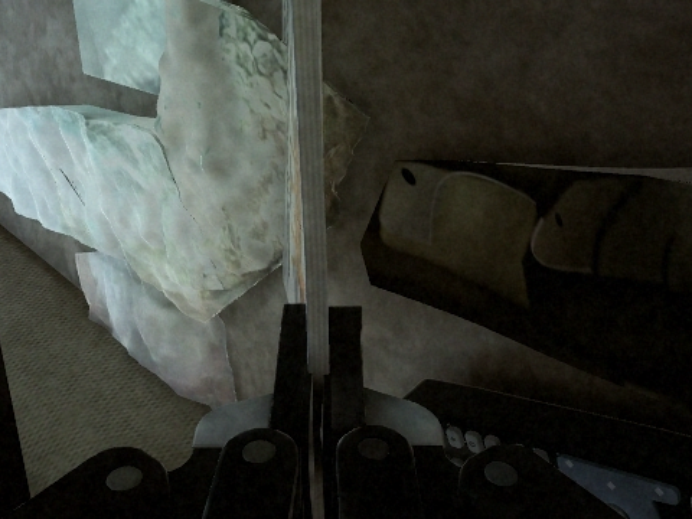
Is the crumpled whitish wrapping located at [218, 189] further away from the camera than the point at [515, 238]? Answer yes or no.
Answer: Yes.
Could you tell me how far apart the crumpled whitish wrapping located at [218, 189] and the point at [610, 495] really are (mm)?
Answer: 203
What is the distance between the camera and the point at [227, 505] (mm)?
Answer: 127
